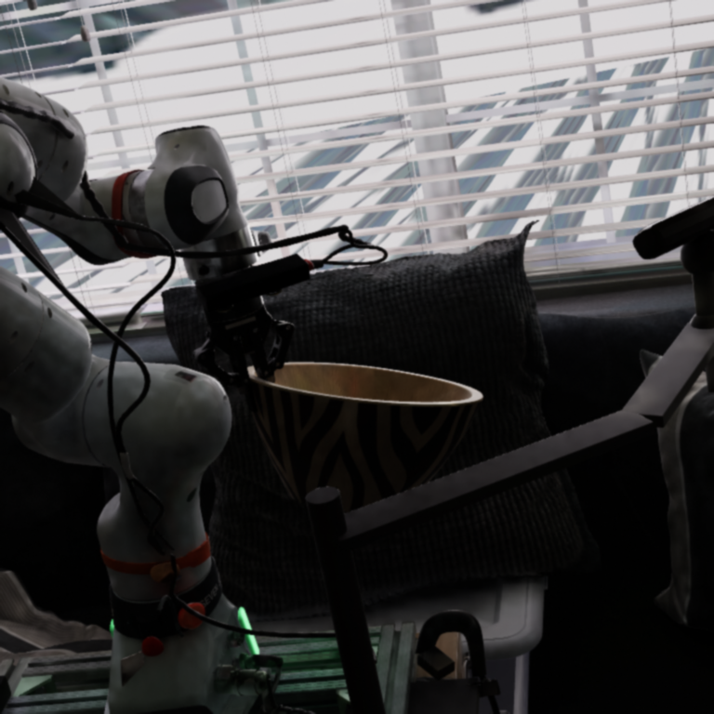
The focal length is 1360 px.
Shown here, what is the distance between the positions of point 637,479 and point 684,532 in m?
0.229

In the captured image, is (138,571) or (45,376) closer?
(45,376)

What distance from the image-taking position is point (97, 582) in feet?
8.052

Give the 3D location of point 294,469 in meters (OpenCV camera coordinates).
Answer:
(-0.078, 0.140, 1.686)

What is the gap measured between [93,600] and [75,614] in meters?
0.045

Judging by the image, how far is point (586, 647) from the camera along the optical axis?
2.015m

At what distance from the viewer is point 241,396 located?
80.75 inches

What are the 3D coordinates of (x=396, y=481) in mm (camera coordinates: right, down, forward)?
(49, 153, 1673)

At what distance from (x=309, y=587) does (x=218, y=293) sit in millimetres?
571

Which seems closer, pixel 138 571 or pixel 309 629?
pixel 138 571

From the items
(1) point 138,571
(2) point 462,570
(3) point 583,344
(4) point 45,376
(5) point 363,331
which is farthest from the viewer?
(3) point 583,344

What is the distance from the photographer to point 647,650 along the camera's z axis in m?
1.983

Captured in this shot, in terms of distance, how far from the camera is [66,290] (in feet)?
3.894

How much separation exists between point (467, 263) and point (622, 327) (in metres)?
0.314

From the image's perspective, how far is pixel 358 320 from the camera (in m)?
2.058

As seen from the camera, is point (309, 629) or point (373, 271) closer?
point (309, 629)

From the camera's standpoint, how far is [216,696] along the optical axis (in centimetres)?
143.7

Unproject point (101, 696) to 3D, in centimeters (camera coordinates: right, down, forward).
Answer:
(-29.0, 38.7, 154.6)

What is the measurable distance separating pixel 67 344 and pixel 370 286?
2.937 ft

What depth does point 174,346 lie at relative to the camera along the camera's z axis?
2.195 m

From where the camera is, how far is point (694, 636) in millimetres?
1993

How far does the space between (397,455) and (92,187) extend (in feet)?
1.570

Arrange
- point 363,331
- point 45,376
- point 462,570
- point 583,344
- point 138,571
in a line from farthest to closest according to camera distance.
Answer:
point 583,344, point 363,331, point 462,570, point 138,571, point 45,376
